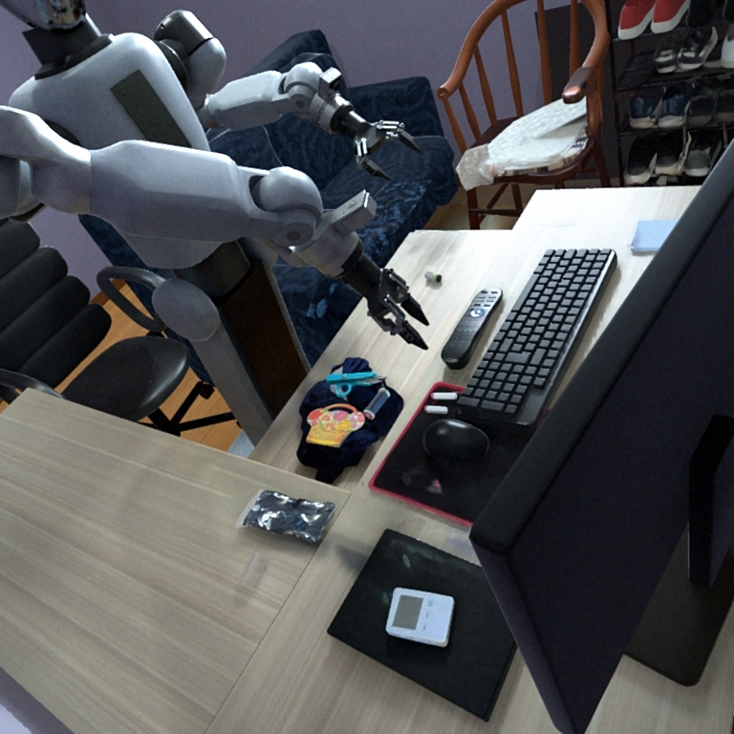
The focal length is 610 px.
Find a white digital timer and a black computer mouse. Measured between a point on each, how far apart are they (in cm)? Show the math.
White digital timer: at (409, 619), depth ≈ 68.5 cm
Black computer mouse: at (444, 442), depth ≈ 84.0 cm
Offset in the image plane ≈ 18.9 cm
Depth offset = 84.0 - 68.5 = 15.5 cm
Total distance = sqrt(offset in the image plane^2 + depth offset^2) = sqrt(18.9^2 + 15.5^2) = 24.4 cm
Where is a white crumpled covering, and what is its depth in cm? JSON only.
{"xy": [540, 126], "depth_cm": 208.9}
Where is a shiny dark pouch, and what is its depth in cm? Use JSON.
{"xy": [276, 518], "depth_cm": 87.5}
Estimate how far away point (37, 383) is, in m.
1.733
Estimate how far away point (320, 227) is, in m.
0.848
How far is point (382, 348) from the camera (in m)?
1.213
